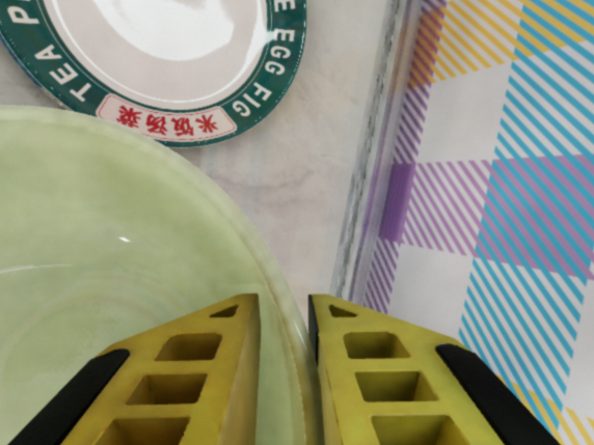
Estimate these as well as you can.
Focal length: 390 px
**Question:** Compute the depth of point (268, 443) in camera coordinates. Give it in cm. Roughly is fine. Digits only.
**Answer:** 11

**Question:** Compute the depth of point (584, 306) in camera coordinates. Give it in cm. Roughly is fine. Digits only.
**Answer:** 27

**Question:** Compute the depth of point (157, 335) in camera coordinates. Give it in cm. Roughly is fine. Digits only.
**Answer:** 7

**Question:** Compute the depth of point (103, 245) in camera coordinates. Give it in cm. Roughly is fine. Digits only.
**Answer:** 14

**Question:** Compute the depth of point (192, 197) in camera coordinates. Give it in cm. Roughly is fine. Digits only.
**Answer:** 10

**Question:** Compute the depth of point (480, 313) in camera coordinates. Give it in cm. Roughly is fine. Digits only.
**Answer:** 33

